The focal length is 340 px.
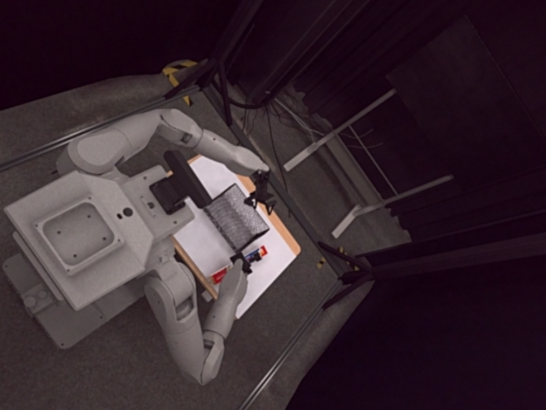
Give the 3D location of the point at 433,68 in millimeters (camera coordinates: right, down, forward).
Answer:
(1001, -848, 2094)

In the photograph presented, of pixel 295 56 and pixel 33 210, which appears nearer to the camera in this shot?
pixel 33 210

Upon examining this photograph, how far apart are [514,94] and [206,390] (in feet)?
8.317

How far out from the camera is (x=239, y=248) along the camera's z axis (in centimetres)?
179.0

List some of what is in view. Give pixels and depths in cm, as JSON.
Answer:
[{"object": "black wire mesh basket", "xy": [255, 238], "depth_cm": 176.2}]

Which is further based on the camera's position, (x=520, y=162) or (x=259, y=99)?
(x=259, y=99)

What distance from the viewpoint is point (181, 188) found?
876 millimetres

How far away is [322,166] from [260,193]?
1815 millimetres

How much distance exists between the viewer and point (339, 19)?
2.254m

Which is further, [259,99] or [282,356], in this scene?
[259,99]

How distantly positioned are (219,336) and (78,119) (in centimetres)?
175.3

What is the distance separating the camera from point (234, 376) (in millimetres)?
2216

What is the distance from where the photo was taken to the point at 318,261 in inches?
113.48

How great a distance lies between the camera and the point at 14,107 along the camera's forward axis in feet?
6.604

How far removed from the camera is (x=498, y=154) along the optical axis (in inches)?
83.37

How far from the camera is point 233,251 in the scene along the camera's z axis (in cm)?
176.7

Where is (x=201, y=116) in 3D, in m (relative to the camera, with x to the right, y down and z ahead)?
(-0.575, -0.706, 2.695)

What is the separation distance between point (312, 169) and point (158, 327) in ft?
6.208
